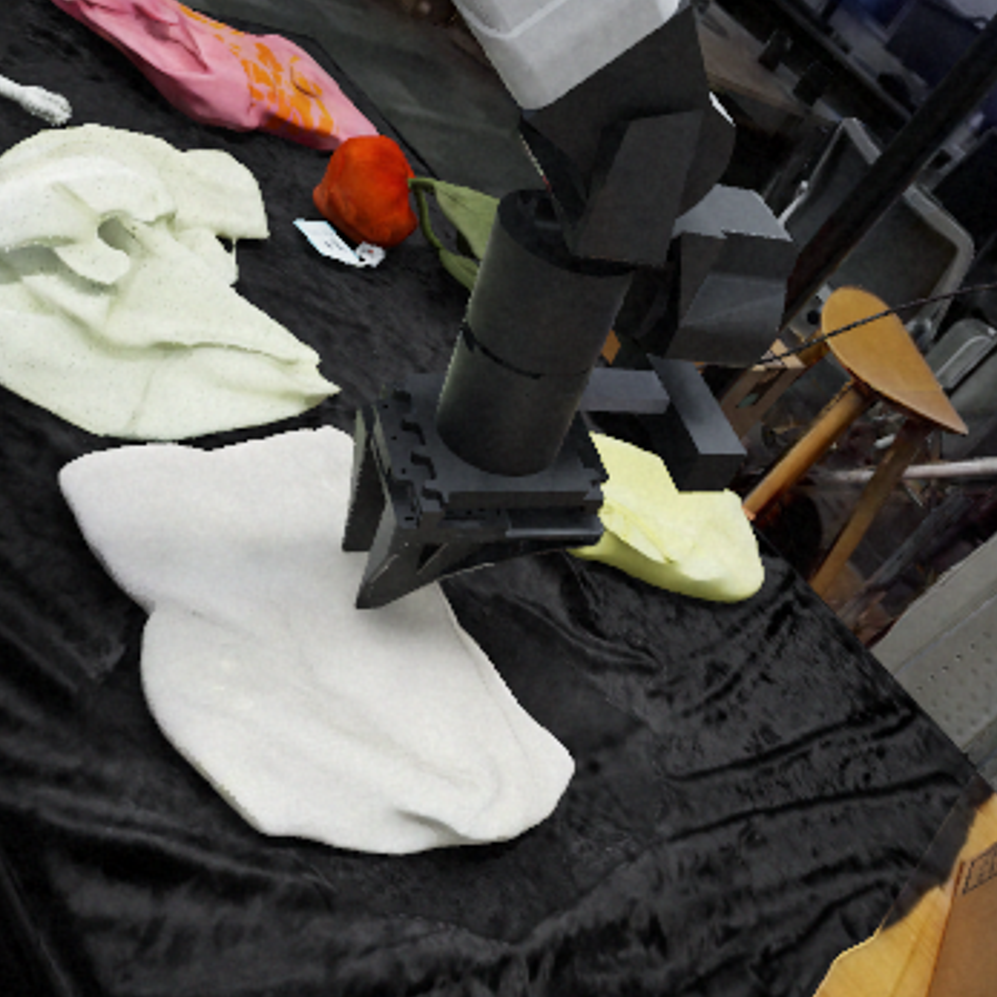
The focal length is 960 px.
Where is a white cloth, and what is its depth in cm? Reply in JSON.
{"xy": [392, 742], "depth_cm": 43.0}
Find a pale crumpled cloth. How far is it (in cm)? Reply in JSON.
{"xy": [142, 314], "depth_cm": 52.9}
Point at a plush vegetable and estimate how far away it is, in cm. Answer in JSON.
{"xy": [363, 170], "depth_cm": 70.8}
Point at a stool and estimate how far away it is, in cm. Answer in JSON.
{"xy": [883, 360], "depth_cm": 175.7}
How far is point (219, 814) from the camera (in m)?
0.395
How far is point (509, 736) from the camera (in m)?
0.479
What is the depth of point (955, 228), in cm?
179.2
